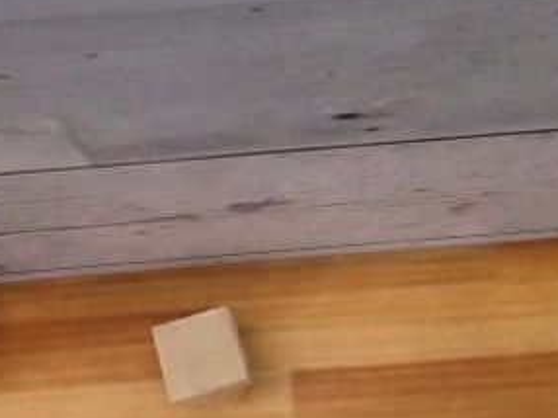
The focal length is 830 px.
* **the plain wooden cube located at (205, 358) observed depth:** 29.6 centimeters
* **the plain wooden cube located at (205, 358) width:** 3.0 centimeters
